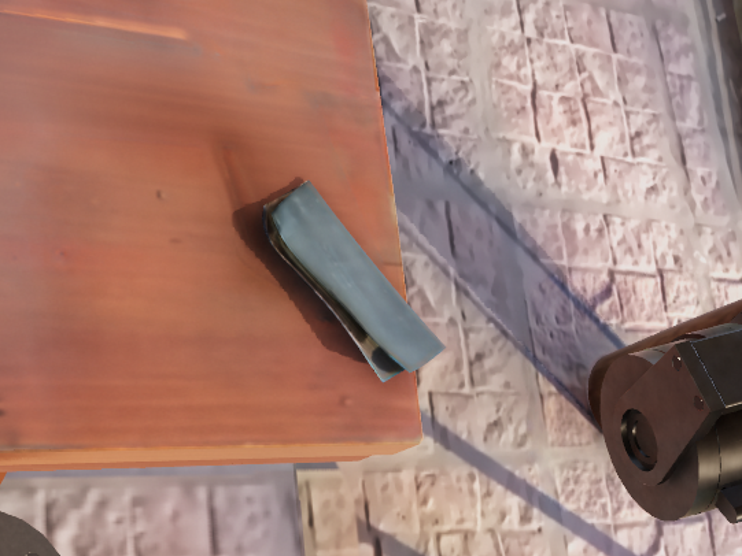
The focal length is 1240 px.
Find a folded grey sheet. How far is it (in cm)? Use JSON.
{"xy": [298, 223], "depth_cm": 71.5}
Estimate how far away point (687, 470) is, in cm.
45.2
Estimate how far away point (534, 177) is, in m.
1.900
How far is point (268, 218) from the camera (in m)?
0.713
